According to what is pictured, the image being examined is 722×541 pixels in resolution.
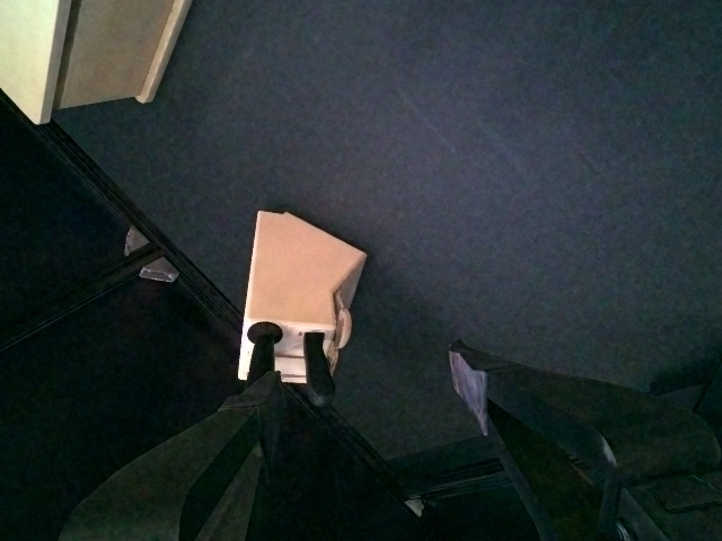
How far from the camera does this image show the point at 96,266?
44.6 cm

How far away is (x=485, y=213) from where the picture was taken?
0.303 meters

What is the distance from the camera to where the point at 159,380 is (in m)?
0.427

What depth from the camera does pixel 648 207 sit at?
0.255 m

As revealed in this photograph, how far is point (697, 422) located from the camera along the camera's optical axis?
0.250 feet

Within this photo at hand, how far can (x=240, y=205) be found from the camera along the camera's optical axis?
41.0cm

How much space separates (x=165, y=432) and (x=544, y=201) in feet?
1.341

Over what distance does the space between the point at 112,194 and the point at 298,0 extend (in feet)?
1.075

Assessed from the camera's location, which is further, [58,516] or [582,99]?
[58,516]

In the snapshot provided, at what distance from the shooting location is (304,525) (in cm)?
44.0

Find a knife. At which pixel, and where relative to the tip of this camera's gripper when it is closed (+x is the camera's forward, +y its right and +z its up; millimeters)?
[313,362], offset (111, -33, -24)

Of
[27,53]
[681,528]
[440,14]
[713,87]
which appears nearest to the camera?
[681,528]

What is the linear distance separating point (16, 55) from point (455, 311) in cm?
38.5

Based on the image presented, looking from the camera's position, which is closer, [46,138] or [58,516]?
[58,516]

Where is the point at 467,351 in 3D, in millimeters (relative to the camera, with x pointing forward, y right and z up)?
(143, 38, -29)

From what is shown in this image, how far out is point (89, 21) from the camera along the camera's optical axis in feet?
0.912

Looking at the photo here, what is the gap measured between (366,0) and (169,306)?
380mm

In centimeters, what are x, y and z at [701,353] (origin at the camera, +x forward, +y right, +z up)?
(28.3, 24.0, -5.8)
